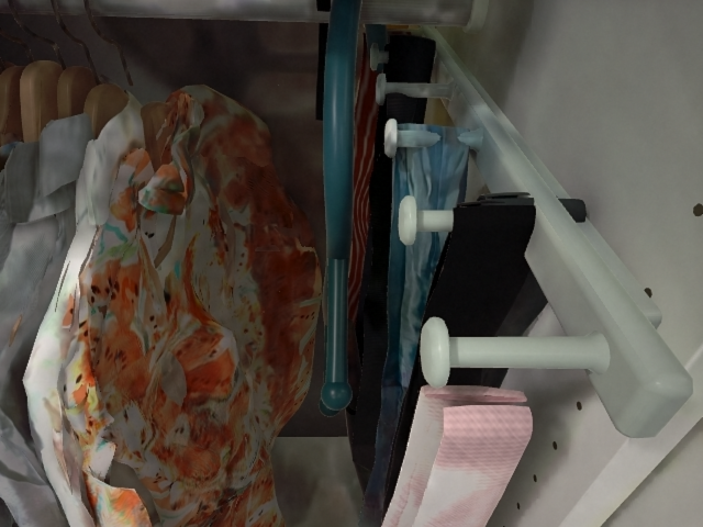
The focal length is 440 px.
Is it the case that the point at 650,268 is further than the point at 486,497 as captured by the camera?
No

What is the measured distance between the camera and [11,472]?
29.7cm

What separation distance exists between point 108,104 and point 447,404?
332 millimetres

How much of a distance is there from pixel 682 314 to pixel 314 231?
646mm

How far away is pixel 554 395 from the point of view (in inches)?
8.08

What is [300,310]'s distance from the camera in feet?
2.591

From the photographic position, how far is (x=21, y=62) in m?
0.576

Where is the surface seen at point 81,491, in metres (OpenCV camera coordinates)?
(-0.201, 0.170, 0.330)

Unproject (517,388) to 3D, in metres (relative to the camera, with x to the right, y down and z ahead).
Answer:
(0.092, 0.069, 0.246)

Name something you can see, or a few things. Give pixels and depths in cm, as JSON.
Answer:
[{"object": "white floral shirt", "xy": [63, 453], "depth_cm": 31.2}, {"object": "orange patterned shirt", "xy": [137, 422], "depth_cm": 37.1}, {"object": "pink tie", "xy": [471, 436], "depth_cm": 13.8}, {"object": "curved teal tube", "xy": [342, 187], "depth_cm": 27.5}]

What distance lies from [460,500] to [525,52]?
0.224 meters

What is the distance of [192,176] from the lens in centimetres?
36.3

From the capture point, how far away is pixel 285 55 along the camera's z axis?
577 millimetres

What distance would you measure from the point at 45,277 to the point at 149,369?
0.366 feet

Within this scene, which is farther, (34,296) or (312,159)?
(312,159)

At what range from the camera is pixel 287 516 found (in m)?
0.892

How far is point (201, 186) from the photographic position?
0.499 metres

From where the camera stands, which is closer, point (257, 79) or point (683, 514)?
point (683, 514)
